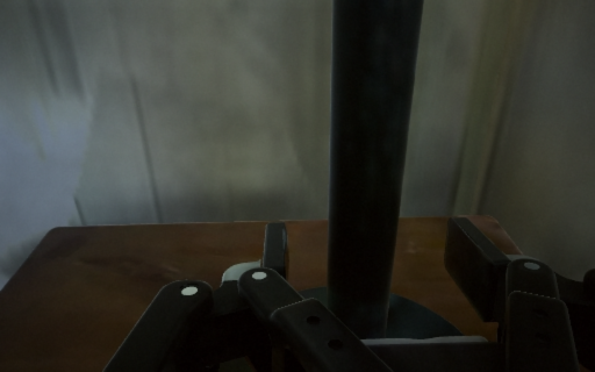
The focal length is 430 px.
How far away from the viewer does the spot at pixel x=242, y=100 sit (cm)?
roughly 45.0 centimetres
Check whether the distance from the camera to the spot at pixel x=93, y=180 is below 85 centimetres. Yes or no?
yes
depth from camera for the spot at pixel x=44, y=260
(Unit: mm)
roughly 358 millimetres
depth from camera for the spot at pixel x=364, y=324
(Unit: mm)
roughly 170 millimetres
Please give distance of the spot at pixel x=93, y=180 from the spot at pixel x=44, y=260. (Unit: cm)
roughly 12.8 centimetres
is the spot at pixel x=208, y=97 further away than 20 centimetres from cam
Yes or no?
yes
